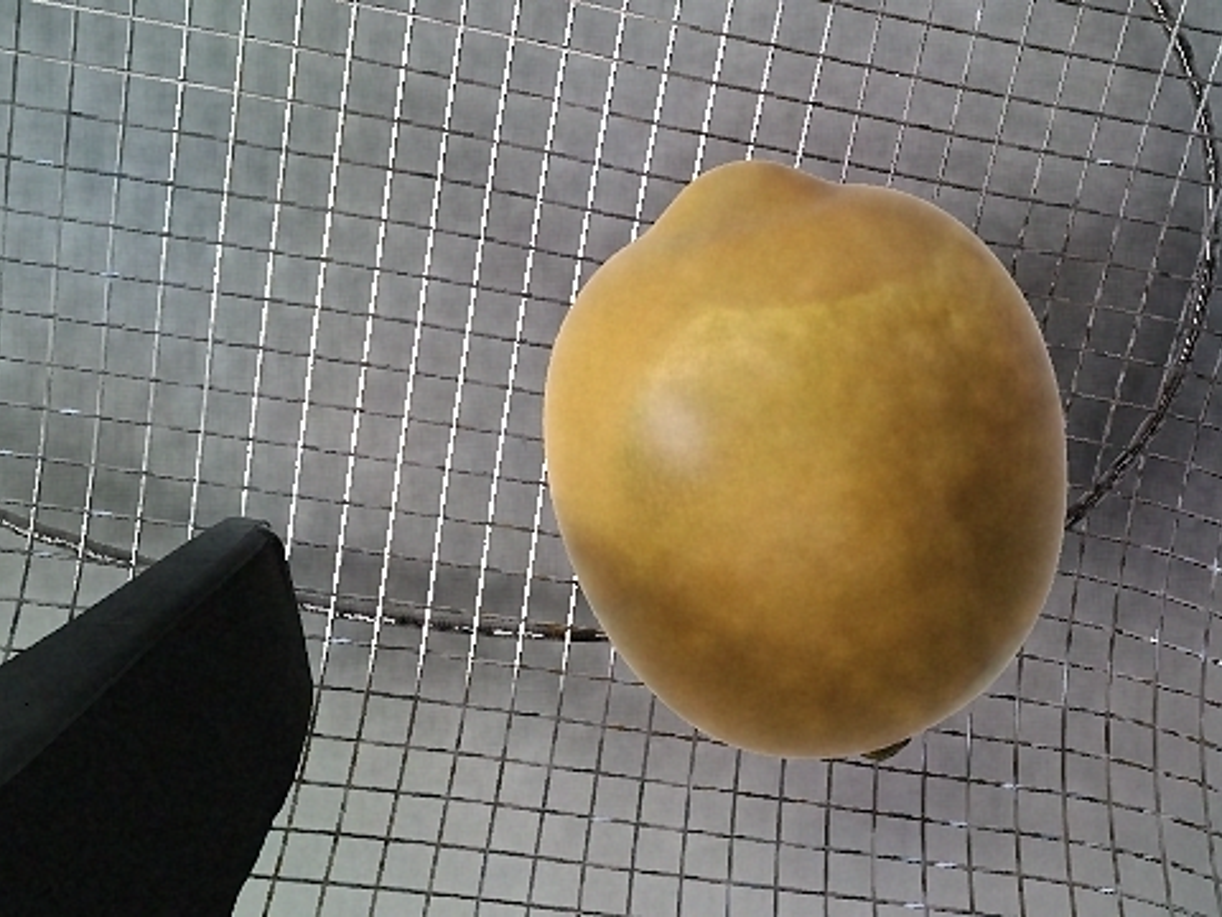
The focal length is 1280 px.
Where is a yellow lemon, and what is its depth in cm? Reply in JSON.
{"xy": [749, 541], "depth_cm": 11.6}
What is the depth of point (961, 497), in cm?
11.8
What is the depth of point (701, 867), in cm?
20.3
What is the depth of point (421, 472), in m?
0.181
